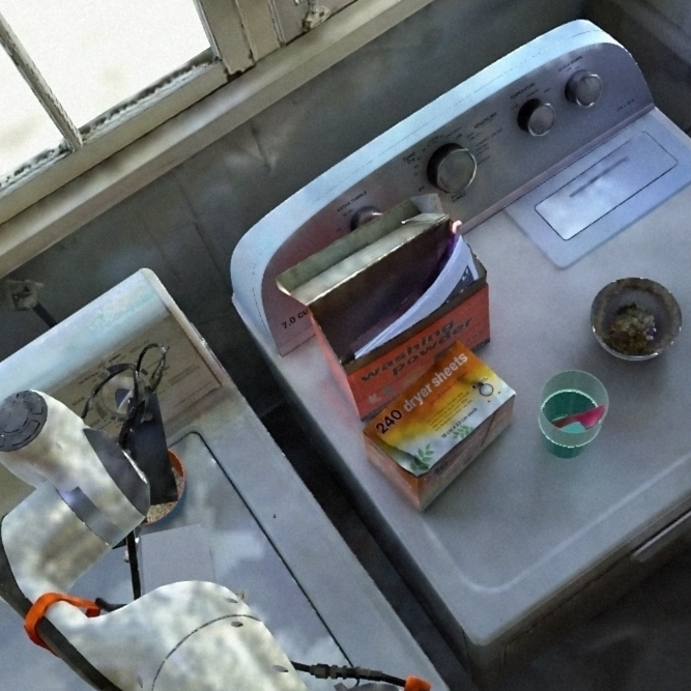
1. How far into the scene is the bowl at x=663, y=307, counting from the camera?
1.35 meters.
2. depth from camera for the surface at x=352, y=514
2.26 meters.
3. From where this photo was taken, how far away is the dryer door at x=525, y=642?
1.53 meters.
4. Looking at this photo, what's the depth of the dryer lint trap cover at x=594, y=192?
1.48 meters.
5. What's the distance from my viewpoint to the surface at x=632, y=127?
1.52 meters.
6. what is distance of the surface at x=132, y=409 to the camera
1.08 meters.
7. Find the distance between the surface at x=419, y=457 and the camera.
1.20 meters.
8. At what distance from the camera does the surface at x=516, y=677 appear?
2.06 meters.
